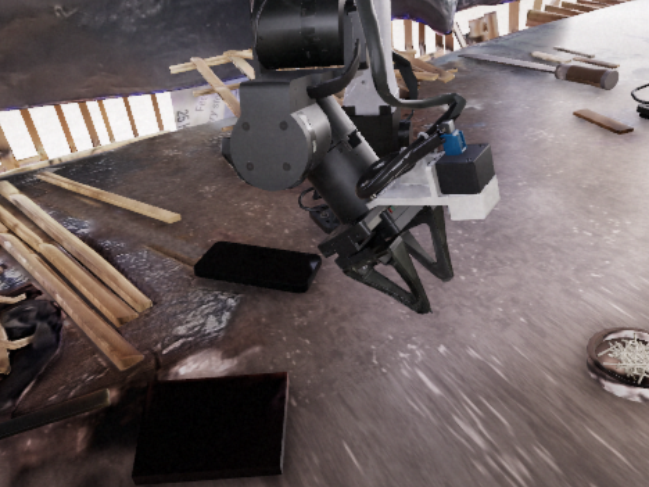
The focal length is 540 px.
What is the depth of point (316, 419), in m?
0.47
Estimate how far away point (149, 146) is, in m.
1.11
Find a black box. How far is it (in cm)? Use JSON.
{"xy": [200, 439], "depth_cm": 45.3}
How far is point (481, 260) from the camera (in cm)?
64.3
